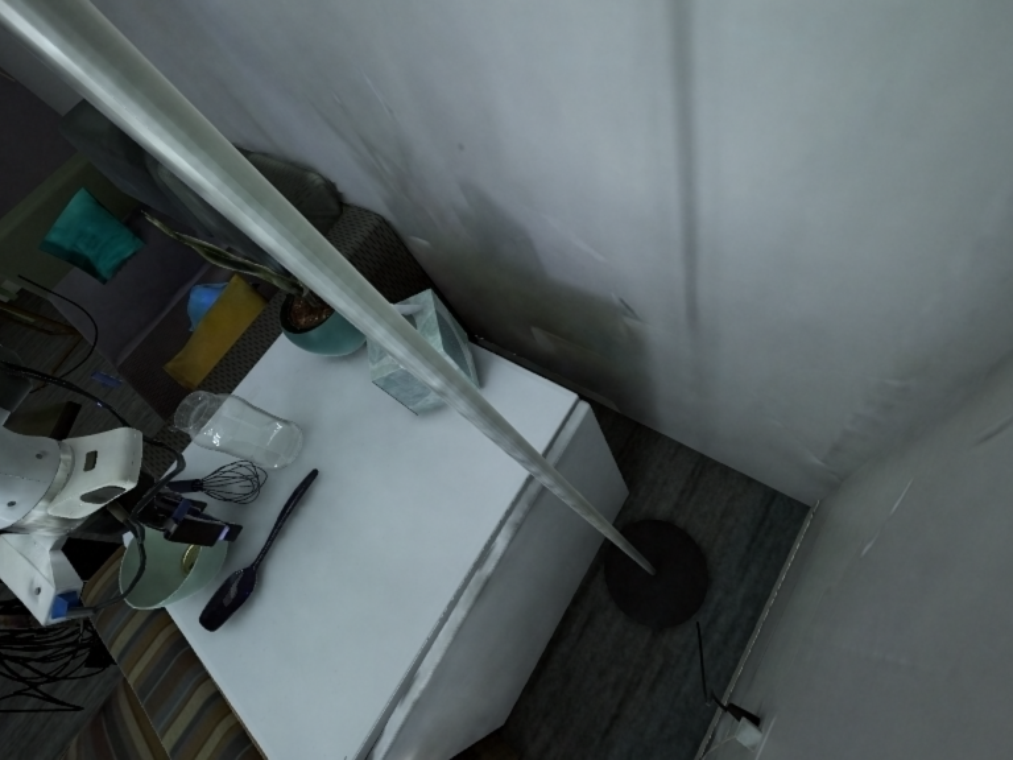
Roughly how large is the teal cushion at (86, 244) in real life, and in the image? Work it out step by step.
True span ~ 22.6 cm
Edges: (69, 263), (114, 215)
Span in the image = sqrt((114 - 69)**2 + (263 - 215)**2) = 66 px
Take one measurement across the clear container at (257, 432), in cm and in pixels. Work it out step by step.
True span ~ 8.3 cm
Edges: (229, 455), (248, 402)
Span in the image = sqrt((248 - 229)**2 + (455 - 402)**2) = 56 px
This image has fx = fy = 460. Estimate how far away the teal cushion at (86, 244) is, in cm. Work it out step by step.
Depth = focal length * true span / span in the image = 460 * 22.6 / 66 = 157.5 cm
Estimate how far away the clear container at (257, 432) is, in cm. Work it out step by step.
Depth = focal length * true span / span in the image = 460 * 8.3 / 56 = 68.2 cm
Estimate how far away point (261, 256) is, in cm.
130.6
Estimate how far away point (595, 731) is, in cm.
104.8
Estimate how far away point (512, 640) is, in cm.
82.6
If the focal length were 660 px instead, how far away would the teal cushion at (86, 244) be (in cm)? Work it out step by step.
Depth = focal length * true span / span in the image = 660 * 22.6 / 66 = 226.0 cm
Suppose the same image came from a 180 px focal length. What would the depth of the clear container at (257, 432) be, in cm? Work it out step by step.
Depth = focal length * true span / span in the image = 180 * 8.3 / 56 = 26.7 cm
